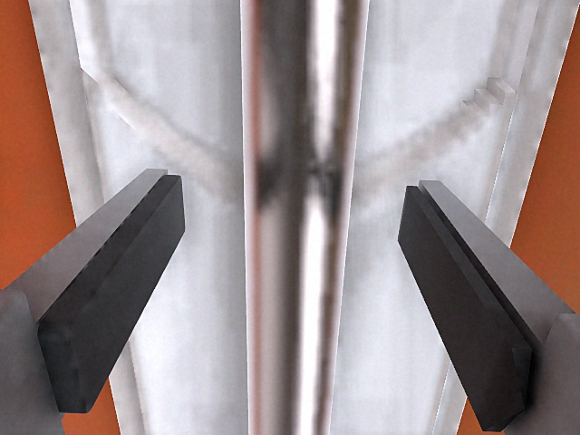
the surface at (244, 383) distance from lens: 5 inches
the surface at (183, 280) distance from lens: 4 inches
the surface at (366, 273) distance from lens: 4 inches
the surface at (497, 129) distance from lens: 4 inches
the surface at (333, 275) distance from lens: 3 inches
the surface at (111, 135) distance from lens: 4 inches
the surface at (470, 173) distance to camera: 4 inches
